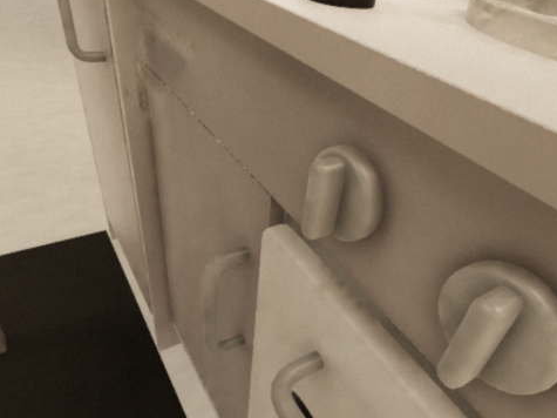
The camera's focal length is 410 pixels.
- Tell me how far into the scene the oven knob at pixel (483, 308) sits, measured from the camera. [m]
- 0.094 metres
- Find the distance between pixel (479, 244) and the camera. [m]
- 0.116 metres
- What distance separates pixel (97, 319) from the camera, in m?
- 0.634 metres
